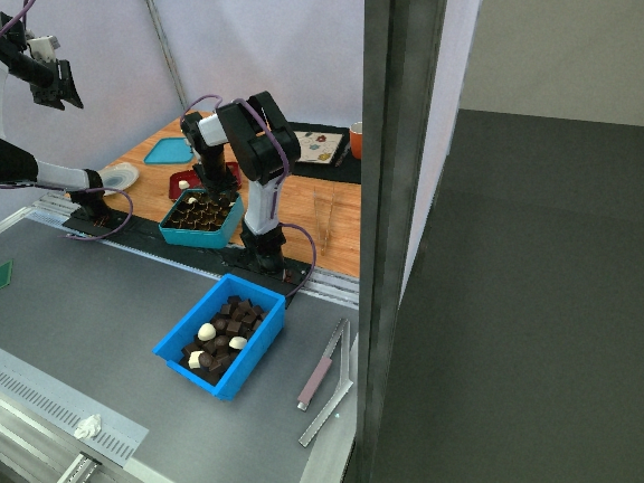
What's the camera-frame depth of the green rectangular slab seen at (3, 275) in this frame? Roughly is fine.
About 90 cm from the camera.
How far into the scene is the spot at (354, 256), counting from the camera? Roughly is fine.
Looks like 89 cm.
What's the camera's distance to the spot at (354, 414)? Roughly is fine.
Somewhere near 61 cm.
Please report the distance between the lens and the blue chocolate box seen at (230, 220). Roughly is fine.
The blue chocolate box seen at (230, 220) sits about 96 cm away.
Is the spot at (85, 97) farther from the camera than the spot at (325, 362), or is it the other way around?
The farther one is the spot at (85, 97).
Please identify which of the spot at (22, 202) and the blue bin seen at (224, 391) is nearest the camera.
Looks like the blue bin seen at (224, 391).
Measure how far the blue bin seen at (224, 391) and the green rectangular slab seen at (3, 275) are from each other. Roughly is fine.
About 77 cm, straight-line.
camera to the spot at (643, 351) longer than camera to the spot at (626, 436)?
yes
